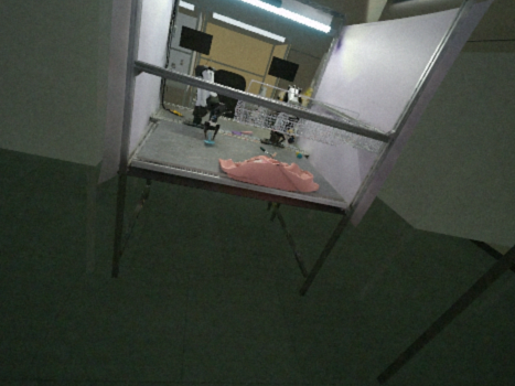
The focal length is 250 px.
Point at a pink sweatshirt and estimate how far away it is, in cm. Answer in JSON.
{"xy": [260, 172], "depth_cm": 117.7}
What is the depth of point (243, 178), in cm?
118.4
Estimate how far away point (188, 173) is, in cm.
116.7
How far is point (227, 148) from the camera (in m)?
1.57
